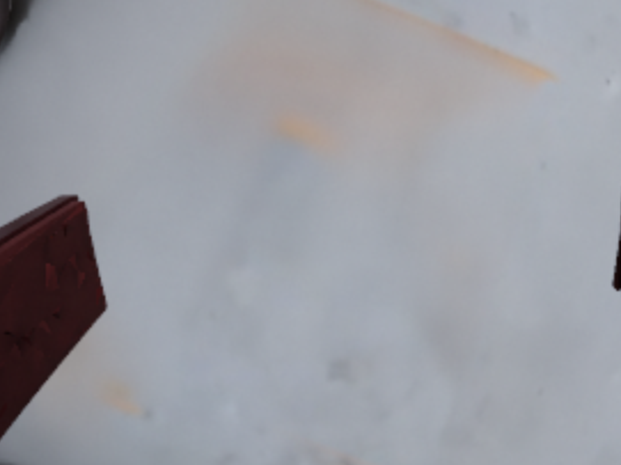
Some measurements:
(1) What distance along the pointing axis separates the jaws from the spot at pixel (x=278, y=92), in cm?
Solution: 44.1cm.
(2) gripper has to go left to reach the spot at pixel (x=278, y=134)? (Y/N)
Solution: Y.
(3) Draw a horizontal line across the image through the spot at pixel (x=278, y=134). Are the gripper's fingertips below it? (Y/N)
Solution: Y.
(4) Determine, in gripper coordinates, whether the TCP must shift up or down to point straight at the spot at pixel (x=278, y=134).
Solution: Down.
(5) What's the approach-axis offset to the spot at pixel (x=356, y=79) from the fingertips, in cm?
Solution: 44.8cm.
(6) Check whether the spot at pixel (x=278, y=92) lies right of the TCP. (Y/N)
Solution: N.
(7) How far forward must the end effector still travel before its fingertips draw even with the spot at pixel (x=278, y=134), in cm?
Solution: 42.7cm.
